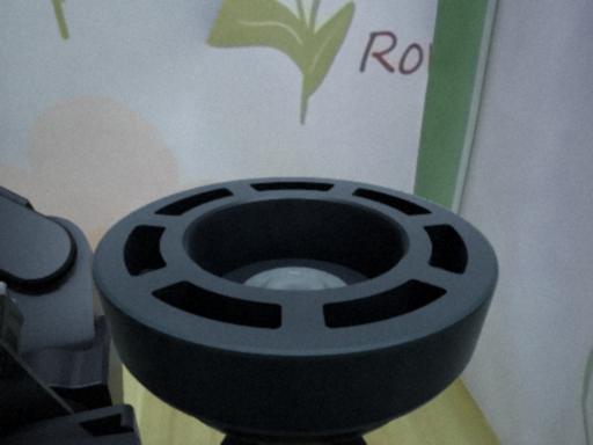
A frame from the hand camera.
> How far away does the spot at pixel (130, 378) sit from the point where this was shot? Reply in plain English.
In camera coordinates, the spot at pixel (130, 378) has a depth of 622 mm.
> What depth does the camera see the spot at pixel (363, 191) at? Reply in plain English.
The z-distance from the camera to the spot at pixel (363, 191) is 95 mm.
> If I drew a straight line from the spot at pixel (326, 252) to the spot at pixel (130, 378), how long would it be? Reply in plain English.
The straight-line distance between the spot at pixel (326, 252) and the spot at pixel (130, 378) is 608 mm.
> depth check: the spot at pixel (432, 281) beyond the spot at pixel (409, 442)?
No.
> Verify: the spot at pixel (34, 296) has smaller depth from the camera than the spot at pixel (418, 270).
No.
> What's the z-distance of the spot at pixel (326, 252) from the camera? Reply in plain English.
Seen from the camera, the spot at pixel (326, 252) lies at a depth of 92 mm.
